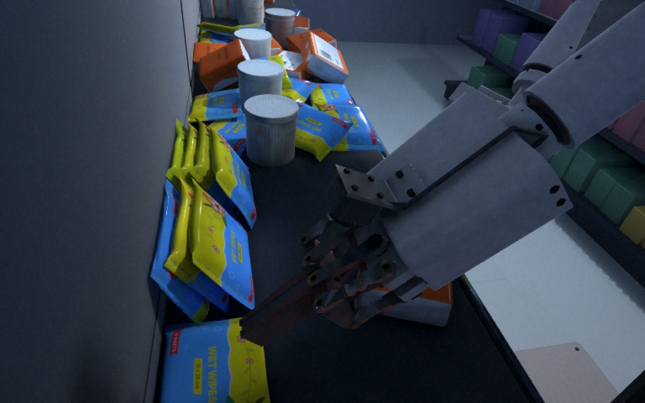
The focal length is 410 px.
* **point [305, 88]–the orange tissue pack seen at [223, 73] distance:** 153 millimetres
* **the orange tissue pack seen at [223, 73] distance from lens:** 735 millimetres
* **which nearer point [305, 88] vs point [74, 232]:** Point [74, 232]
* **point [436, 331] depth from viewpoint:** 388 millimetres
